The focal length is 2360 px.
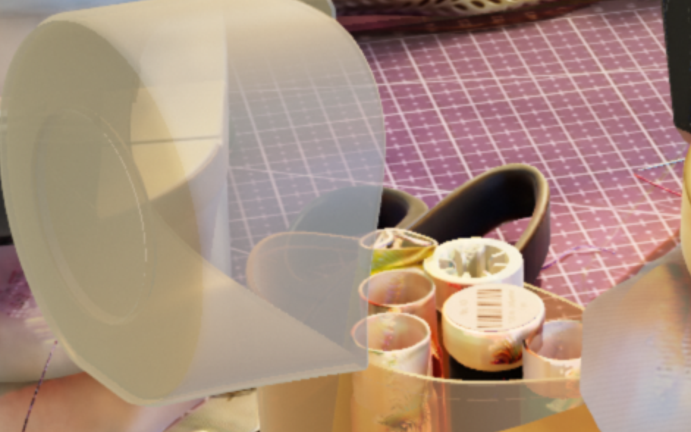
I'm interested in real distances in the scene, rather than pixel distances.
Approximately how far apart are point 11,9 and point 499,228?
0.429ft

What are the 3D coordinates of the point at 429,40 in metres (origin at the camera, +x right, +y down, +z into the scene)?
(0.024, -0.051, 0.690)

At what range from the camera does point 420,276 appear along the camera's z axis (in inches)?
17.43

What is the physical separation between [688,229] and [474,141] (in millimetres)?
312

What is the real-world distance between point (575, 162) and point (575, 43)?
7.8cm

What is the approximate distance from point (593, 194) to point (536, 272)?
0.056 m

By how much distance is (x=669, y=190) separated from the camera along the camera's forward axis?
59.3 cm

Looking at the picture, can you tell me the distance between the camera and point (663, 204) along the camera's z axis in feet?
1.932

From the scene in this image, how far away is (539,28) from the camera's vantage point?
693 millimetres

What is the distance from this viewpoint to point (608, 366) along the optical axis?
0.309 meters

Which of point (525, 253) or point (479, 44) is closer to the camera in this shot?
point (525, 253)

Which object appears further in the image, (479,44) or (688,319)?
(479,44)

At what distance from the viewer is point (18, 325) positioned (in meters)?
0.478

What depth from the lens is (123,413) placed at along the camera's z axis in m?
0.498

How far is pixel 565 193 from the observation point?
1.961 ft

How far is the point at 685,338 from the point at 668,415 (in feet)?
0.042

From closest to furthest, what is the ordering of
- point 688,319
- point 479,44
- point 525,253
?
point 688,319, point 525,253, point 479,44

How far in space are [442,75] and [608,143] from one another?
6.5 centimetres

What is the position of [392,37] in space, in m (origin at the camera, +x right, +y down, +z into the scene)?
(0.014, -0.052, 0.694)

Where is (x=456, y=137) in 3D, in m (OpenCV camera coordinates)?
(0.030, -0.021, 0.631)

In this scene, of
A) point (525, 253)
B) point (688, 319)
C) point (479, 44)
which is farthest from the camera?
point (479, 44)

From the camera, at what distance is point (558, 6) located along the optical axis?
707mm
